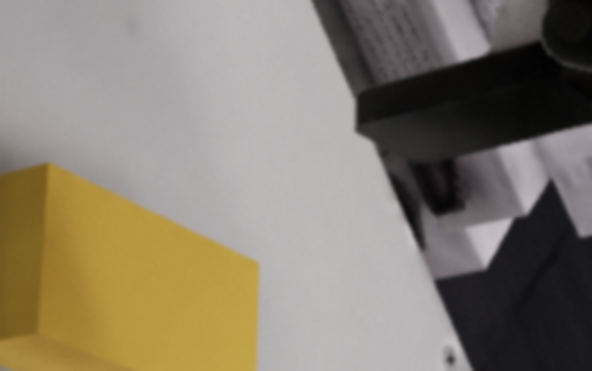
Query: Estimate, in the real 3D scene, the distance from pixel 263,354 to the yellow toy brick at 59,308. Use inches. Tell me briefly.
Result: ~3.9 in
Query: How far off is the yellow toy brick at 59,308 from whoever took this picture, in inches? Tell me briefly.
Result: Roughly 15.3 in from the viewpoint.
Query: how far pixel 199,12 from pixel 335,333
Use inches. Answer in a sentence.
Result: That's roughly 3.2 in.
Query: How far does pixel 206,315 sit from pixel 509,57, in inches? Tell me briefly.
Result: ~3.9 in
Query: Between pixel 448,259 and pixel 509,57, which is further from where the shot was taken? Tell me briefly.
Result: pixel 448,259
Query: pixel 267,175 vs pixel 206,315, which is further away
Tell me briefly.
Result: Farther: pixel 267,175
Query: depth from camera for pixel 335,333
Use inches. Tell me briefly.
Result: 19.9 in or so.
